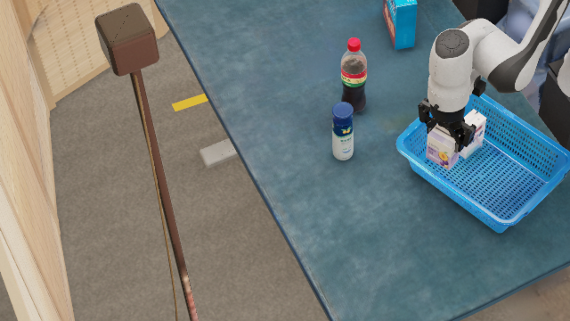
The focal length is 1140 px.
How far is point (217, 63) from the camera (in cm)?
298.8
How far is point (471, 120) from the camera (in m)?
2.70
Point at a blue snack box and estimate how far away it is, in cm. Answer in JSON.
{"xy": [403, 31], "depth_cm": 293.4}
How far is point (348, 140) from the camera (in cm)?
272.5
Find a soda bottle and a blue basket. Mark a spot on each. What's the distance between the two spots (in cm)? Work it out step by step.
Soda bottle: at (353, 81), depth ≈ 276.0 cm
Blue basket: at (404, 141), depth ≈ 269.0 cm
Offset in the image plane ≈ 18.7 cm
Depth offset = 276.0 − 269.0 = 7.0 cm
Straight-line distance = √(offset in the image plane² + depth offset²) = √(18.7² + 7.0²) = 20.0 cm
